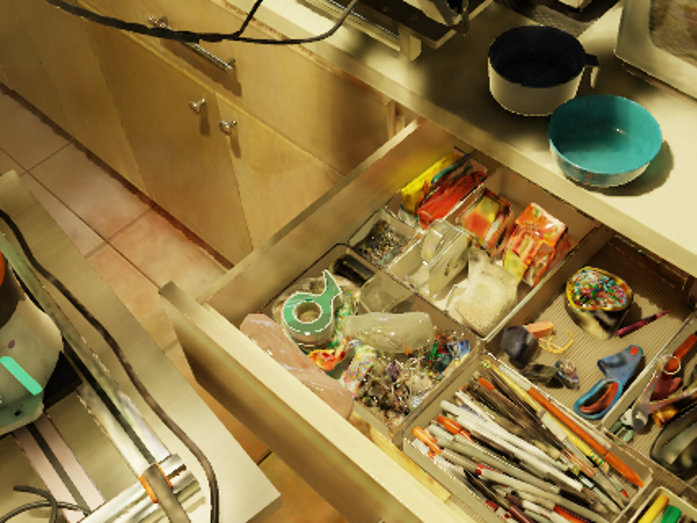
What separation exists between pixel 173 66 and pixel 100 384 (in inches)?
28.10

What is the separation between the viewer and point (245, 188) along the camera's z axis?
1578 mm

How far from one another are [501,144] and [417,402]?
11.98 inches

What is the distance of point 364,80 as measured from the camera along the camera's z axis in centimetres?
107.2

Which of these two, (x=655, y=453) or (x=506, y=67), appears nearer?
(x=655, y=453)

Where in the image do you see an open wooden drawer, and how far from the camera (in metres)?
[288, 415], 0.855 metres

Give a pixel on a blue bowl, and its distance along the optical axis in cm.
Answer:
[580,146], 93.4 cm

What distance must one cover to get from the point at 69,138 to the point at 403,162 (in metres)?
1.522

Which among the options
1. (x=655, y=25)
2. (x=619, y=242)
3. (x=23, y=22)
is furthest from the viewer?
(x=23, y=22)

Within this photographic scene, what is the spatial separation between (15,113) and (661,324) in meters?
1.982

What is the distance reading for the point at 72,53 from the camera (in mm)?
1783

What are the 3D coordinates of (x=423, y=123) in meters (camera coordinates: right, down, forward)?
(0.094, -0.174, 1.078)

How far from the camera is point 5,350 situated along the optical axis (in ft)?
2.792

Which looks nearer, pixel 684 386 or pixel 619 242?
pixel 684 386

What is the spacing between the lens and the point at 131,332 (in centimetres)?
101.7

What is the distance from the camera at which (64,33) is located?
68.65 inches

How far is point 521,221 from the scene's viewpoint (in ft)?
3.380

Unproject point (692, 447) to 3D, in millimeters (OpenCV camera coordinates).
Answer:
(362, 195, 902)

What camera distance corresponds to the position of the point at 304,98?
1.213 metres
